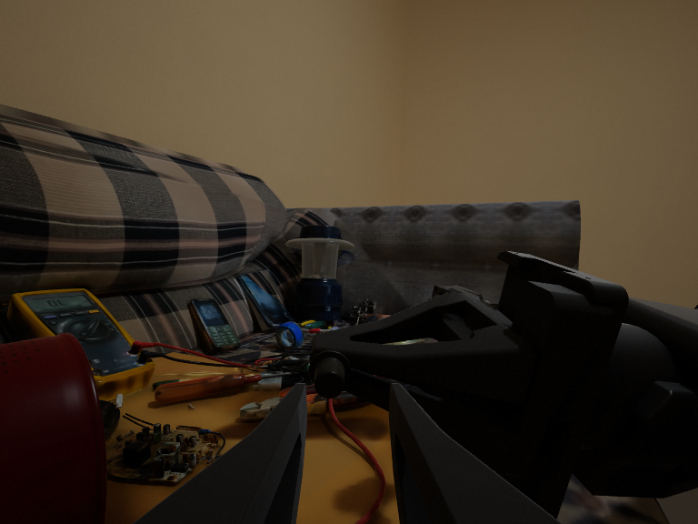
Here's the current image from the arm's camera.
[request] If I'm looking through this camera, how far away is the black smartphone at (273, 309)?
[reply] 76.7 cm
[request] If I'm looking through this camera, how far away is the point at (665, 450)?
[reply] 13.8 cm
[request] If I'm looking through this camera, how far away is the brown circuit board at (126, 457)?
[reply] 27.0 cm
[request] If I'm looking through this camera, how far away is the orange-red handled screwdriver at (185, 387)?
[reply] 38.2 cm
